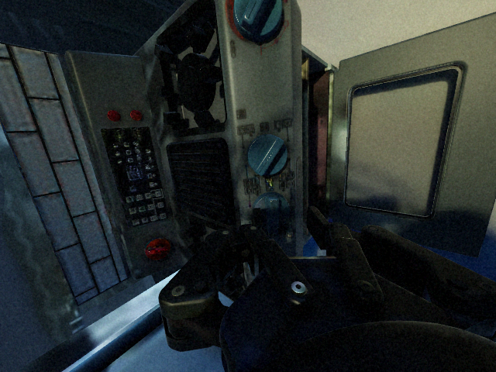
Question: Relative to the hand, does pixel (149, 193) fall on the left or right?
Answer: Left.

Question: how much to nudge the hand left or right for pixel (449, 166)
Answer: 31 centimeters right.

Question: Tell me the sideways offset of pixel (56, 238) relative to the end effector.
Answer: 30 centimeters left.

Question: How far does the hand have to reach forward to get level with pixel (56, 238)?
Answer: 6 centimeters.

